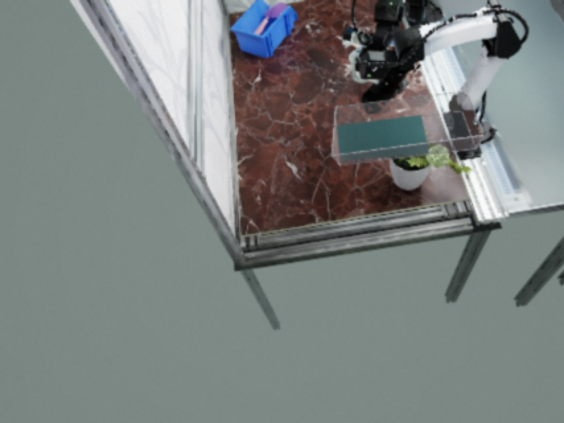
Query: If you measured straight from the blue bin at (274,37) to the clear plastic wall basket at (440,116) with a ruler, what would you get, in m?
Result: It's about 0.92 meters.
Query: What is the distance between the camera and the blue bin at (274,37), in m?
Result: Around 1.78 meters.
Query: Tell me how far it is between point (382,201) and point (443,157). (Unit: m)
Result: My estimate is 0.23 meters.
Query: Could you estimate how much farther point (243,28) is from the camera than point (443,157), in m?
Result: By about 0.57 meters.
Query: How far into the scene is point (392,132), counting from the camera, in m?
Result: Roughly 1.08 meters.
